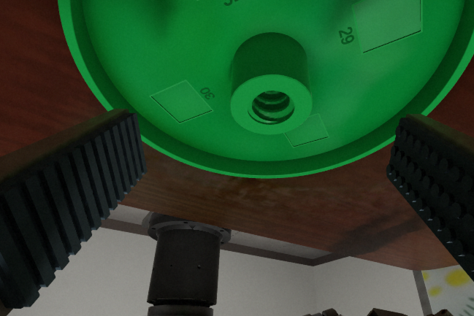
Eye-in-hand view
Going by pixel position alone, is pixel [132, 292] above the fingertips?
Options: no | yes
no
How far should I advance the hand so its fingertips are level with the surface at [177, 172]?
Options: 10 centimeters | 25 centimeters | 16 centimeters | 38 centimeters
16 centimeters
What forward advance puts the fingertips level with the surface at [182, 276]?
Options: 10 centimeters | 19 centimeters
19 centimeters
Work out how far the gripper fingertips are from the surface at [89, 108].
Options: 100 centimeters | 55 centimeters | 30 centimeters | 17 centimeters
17 centimeters
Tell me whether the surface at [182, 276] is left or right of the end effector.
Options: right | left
left
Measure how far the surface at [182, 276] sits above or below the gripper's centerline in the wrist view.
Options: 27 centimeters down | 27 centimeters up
27 centimeters down
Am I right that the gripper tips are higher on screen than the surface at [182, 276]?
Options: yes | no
yes
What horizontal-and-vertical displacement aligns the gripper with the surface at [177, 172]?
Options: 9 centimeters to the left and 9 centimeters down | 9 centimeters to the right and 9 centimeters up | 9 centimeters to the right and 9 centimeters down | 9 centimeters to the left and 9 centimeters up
9 centimeters to the left and 9 centimeters down
